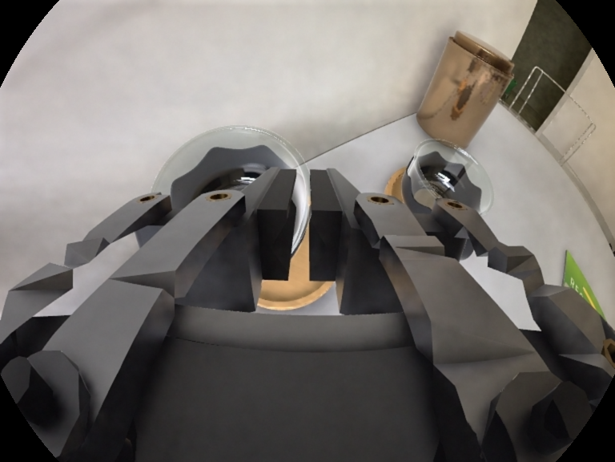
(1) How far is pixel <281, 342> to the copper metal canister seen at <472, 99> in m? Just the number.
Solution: 0.291
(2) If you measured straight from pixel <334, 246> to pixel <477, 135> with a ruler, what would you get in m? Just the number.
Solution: 0.375
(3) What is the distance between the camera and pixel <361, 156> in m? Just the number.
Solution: 0.234
